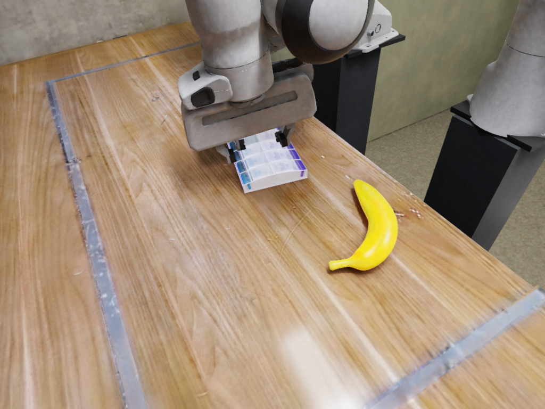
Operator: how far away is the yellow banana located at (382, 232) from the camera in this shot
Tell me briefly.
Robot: 18.1 inches.
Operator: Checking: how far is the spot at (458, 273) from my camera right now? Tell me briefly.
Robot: Depth: 17.7 inches.
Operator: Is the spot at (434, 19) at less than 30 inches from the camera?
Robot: no
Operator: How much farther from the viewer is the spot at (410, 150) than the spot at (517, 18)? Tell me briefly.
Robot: Just about 58.1 inches.
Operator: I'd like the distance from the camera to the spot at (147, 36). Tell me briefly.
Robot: Maybe 45.0 inches.
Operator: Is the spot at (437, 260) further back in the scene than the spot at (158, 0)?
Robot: no
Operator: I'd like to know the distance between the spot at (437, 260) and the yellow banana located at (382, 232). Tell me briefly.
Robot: Straight line: 3.3 inches.
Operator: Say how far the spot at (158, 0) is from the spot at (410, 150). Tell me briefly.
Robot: It's about 59.6 inches.
